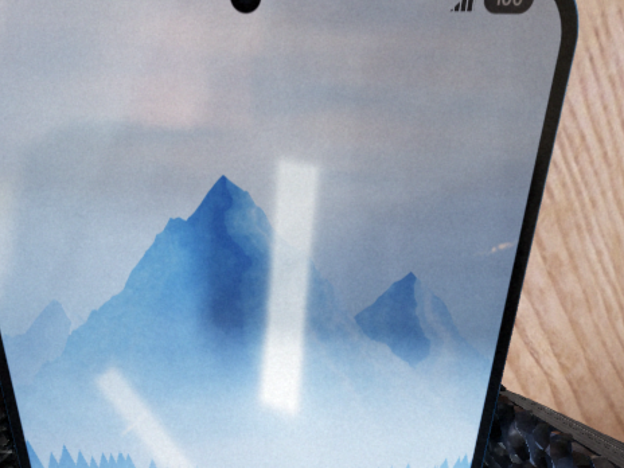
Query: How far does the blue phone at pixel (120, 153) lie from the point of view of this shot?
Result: Roughly 6.4 centimeters.
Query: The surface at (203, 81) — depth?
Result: Roughly 6.1 centimeters.
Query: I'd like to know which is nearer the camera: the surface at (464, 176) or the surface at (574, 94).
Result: The surface at (464, 176).
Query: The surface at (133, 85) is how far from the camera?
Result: Roughly 6.1 centimeters.
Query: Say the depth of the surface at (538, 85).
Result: Roughly 6.4 centimeters.
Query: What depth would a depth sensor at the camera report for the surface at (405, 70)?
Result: Roughly 6.2 centimeters.
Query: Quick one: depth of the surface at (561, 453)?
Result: Roughly 6.9 centimeters.
